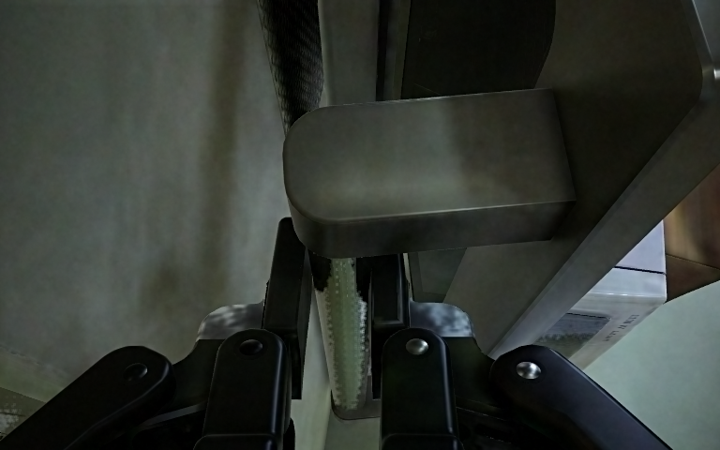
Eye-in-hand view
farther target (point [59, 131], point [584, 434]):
point [59, 131]
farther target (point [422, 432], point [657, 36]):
point [422, 432]
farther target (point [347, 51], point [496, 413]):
point [347, 51]
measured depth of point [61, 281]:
17.0 centimeters
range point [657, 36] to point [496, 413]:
6.6 centimeters
